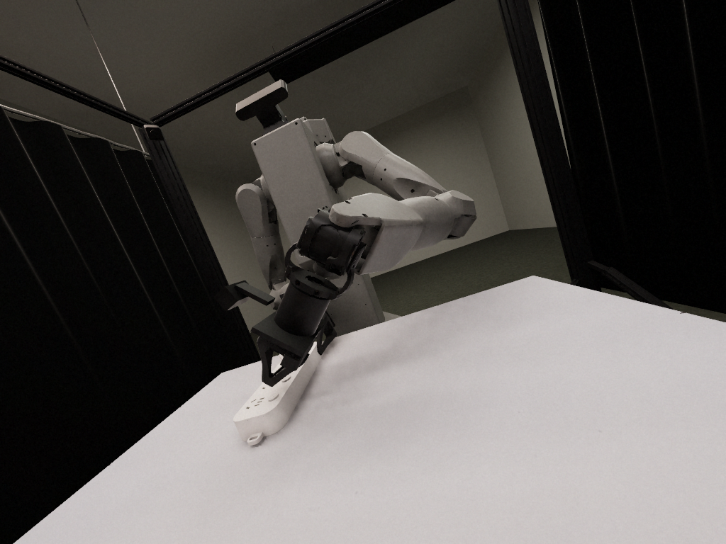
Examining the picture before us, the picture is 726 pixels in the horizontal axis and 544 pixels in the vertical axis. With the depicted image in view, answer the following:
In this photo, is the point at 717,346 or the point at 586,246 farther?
the point at 586,246

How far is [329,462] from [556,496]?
0.179 m

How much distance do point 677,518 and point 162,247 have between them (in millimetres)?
2248

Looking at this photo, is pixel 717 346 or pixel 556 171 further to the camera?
pixel 556 171

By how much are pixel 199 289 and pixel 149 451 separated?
5.558 feet

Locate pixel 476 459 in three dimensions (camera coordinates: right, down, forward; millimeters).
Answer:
(89, 146, 176)

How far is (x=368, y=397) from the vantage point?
29.3cm

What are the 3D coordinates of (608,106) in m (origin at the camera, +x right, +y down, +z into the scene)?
(1.297, -0.874, 1.195)

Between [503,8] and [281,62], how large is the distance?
1174mm

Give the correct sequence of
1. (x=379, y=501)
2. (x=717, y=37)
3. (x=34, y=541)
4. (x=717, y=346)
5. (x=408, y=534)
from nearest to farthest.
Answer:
(x=408, y=534) → (x=379, y=501) → (x=717, y=346) → (x=34, y=541) → (x=717, y=37)

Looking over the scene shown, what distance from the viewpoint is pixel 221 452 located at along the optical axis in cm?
29.1

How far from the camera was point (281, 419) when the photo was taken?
294 mm

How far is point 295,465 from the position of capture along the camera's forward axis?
0.232 metres

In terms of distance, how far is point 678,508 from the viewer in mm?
119

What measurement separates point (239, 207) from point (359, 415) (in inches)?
33.53

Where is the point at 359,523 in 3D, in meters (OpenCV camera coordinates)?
(-0.002, 0.181, 0.162)

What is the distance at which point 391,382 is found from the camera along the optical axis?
1.009 ft

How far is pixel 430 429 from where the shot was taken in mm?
216

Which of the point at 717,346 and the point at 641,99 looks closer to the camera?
the point at 717,346

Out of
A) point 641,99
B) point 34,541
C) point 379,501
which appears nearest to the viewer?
point 379,501

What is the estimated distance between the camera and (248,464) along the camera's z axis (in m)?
0.255

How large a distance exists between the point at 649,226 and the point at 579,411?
1.724m

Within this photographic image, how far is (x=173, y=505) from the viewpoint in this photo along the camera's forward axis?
237 mm
